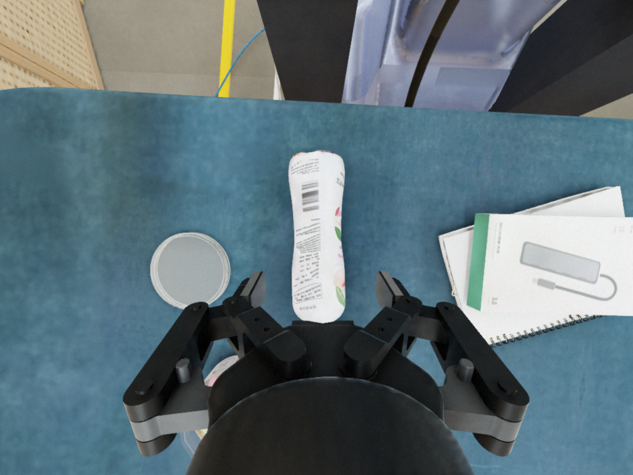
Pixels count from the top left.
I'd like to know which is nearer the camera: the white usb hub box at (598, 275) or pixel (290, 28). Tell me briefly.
The white usb hub box at (598, 275) is closer.
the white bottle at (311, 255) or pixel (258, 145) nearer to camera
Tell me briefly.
The white bottle at (311, 255) is closer to the camera.
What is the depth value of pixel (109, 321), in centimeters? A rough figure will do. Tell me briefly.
Depth: 31 centimetres.
